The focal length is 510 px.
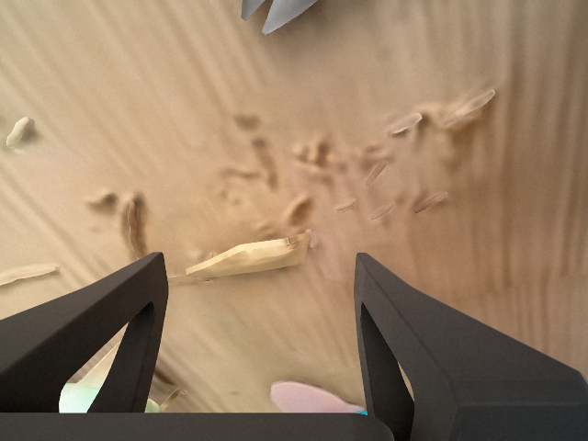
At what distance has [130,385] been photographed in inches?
4.69

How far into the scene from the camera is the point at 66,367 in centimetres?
8.5

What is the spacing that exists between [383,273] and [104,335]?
6.1cm

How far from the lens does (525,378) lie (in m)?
0.066

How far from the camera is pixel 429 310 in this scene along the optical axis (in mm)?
92

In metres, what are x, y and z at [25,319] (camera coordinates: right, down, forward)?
(-0.046, 0.017, 0.087)

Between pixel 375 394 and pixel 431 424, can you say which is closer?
pixel 431 424

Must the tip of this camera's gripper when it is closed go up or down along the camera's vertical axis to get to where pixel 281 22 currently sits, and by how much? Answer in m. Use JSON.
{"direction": "up", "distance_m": 0.051}

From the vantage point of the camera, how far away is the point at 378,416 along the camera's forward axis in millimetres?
115

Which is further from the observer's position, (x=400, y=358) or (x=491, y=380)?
(x=400, y=358)

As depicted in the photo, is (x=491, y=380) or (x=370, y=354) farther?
(x=370, y=354)

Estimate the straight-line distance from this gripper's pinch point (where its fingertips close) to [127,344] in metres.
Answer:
0.040

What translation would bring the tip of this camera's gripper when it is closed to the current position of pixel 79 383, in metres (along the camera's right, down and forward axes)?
(-0.063, 0.041, 0.029)

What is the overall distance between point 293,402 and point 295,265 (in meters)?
0.090

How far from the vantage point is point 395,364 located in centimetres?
12.2

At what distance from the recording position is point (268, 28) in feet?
0.317

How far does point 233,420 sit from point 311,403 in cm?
16.3

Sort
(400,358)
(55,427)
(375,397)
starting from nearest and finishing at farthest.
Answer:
(55,427) < (400,358) < (375,397)

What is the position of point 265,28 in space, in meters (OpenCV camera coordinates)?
(-0.006, -0.036, 0.097)

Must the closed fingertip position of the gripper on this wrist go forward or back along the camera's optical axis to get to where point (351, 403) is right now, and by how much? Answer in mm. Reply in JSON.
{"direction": "forward", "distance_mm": 72}

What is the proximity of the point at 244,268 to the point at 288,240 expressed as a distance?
0.016 metres

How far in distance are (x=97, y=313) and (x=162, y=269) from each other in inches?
1.64

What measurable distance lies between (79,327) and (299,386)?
13.0cm

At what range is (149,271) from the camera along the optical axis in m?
0.125

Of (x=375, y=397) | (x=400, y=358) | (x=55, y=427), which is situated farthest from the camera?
(x=375, y=397)

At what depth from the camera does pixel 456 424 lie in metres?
0.064

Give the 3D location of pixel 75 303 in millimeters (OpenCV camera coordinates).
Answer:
(-41, 16, 95)
